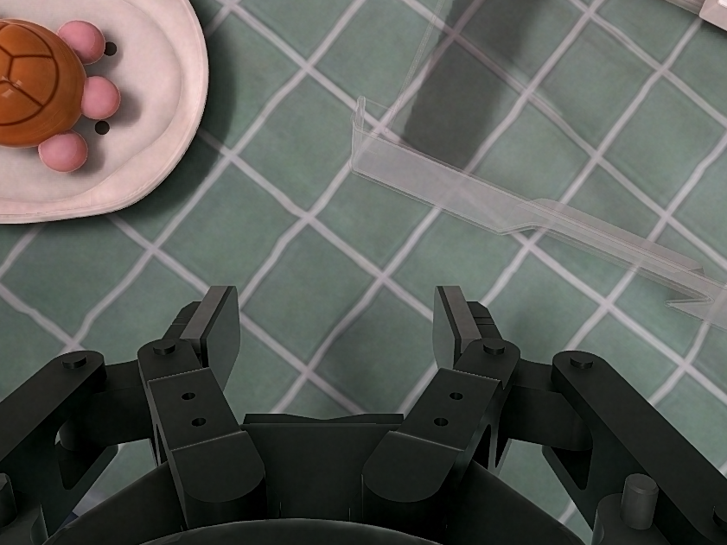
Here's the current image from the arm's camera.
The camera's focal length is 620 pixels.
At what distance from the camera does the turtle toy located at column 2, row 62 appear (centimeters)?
20.6 centimeters
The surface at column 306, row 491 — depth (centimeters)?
10.0 centimeters
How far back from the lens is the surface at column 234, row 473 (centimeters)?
9.1 centimeters
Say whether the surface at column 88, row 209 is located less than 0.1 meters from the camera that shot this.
no
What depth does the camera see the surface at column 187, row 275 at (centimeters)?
24.2 centimeters
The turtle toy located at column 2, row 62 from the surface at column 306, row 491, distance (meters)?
0.187 meters
